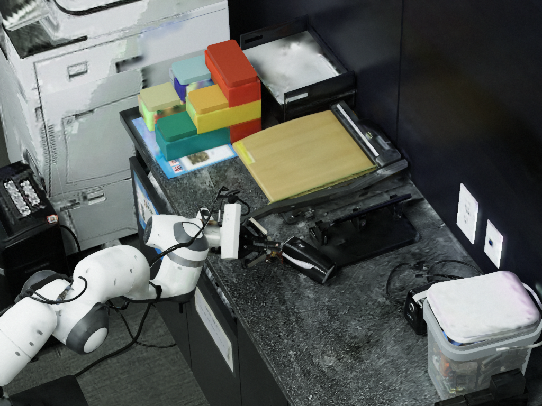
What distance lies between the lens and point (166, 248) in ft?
11.155

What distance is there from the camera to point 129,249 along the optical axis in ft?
10.517

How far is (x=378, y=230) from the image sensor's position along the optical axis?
3.814 metres

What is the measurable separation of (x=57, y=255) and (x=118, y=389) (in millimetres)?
479

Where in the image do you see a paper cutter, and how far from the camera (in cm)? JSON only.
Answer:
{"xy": [321, 174], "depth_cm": 392.2}

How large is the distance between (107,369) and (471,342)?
1.730 m

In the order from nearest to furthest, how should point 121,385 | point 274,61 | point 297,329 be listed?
point 297,329 → point 274,61 → point 121,385

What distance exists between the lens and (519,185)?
132.85 inches

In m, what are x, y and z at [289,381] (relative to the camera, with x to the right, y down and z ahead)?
(0.045, 0.433, 3.476)

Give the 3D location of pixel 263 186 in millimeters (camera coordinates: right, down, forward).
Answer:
(-19, -44, 3892)

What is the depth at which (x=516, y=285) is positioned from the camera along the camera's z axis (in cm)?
333.9

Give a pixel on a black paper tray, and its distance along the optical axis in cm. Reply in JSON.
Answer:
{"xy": [321, 101], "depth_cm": 410.5}

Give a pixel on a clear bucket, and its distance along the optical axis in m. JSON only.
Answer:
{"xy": [476, 317], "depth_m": 3.256}

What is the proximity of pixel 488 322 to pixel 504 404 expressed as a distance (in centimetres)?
24.1

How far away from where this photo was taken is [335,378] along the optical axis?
11.415ft

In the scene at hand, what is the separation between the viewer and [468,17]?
334.3 centimetres

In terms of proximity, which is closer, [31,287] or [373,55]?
[31,287]

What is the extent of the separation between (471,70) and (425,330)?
0.652 m

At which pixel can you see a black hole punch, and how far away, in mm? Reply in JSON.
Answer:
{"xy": [394, 230], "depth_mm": 3812}

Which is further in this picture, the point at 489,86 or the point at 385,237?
the point at 385,237

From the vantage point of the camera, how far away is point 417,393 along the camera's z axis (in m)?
3.442
